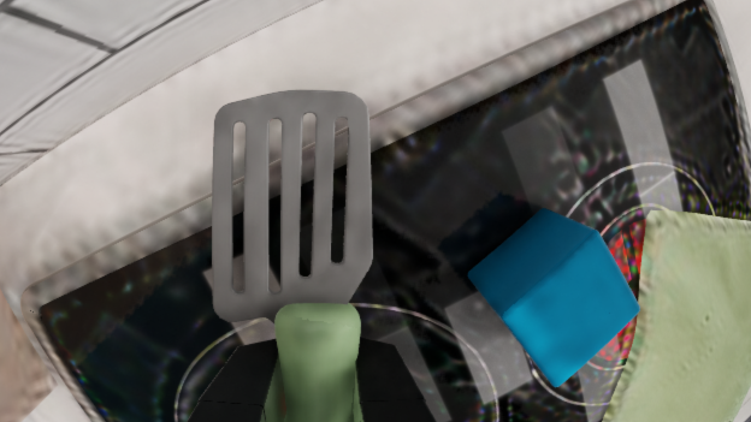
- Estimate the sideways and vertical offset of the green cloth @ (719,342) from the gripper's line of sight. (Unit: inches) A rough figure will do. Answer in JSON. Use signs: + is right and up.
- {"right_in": 7, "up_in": -1}
